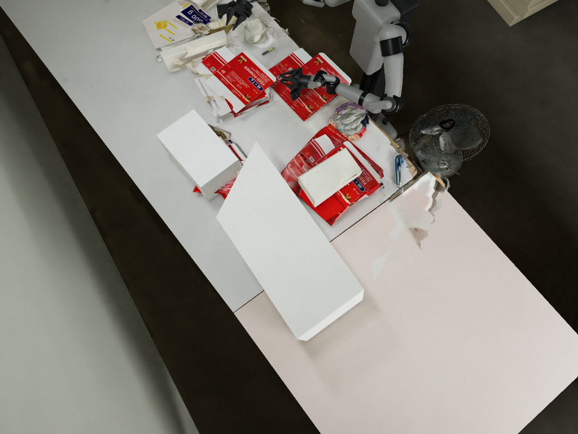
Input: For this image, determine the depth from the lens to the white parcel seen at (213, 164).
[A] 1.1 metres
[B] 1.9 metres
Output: B
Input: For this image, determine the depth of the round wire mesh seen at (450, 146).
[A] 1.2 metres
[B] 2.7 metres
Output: B
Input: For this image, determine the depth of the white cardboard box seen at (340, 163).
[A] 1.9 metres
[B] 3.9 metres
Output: A
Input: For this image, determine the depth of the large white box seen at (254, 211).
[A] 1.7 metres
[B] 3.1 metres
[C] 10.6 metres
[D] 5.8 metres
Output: A
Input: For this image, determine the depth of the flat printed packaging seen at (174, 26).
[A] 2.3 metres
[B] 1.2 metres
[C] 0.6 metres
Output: A
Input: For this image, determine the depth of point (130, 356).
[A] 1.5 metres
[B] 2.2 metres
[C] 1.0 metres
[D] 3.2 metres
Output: B
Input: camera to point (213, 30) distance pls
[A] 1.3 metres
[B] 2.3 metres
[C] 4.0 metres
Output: B
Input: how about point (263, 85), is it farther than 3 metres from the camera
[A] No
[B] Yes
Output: A
